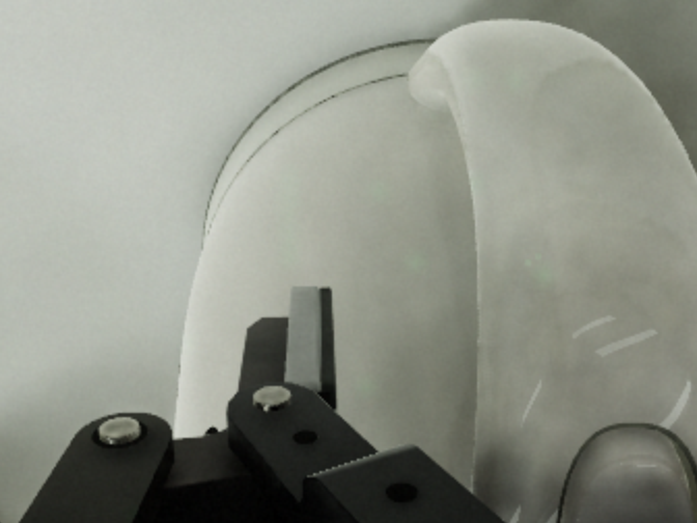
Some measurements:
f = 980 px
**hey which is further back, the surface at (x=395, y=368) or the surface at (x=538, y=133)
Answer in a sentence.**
Depth comparison of the surface at (x=395, y=368) and the surface at (x=538, y=133): the farther is the surface at (x=395, y=368).

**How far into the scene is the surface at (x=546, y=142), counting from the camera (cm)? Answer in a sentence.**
From where the picture was taken, the surface at (x=546, y=142) is about 13.3 centimeters away.

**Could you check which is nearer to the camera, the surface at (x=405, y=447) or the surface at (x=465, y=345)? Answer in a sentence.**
Of the surface at (x=405, y=447) and the surface at (x=465, y=345), the shallower in depth is the surface at (x=405, y=447).

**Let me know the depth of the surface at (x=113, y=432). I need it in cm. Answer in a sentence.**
Looking through the camera, the surface at (x=113, y=432) is about 11.7 centimeters away.

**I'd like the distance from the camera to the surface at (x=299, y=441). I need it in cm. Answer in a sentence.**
From the viewpoint of this photo, the surface at (x=299, y=441) is 11.5 centimeters away.

